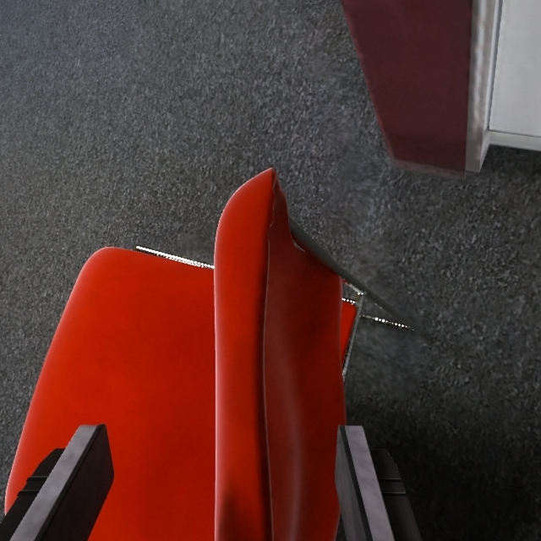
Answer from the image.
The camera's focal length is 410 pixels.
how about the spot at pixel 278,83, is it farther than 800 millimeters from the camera yes
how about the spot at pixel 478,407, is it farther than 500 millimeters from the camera yes
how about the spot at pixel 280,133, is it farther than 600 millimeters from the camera yes
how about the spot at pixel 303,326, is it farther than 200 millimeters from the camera yes
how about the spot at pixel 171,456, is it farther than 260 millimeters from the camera yes
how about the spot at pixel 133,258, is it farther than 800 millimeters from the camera no
